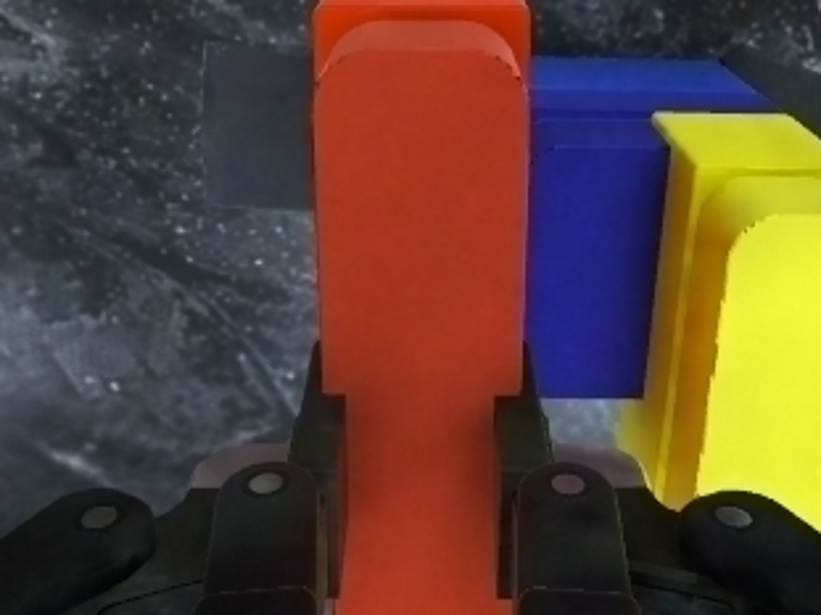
Question: How much left-right adjustment before the fingers are lined up with the square blue brick at (716, 75)? Tell me briefly.
Answer: Probably 7.5cm to the right.

Question: Estimate the camera's range to the square blue brick at (716, 75). Answer in a sentence.
Answer: Its depth is about 26.0cm.

